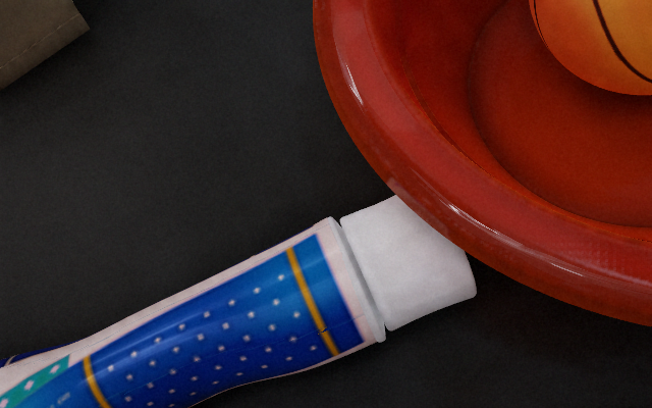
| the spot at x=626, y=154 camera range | 205 millimetres |
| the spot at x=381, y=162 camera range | 157 millimetres |
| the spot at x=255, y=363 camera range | 167 millimetres |
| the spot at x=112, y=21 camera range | 247 millimetres |
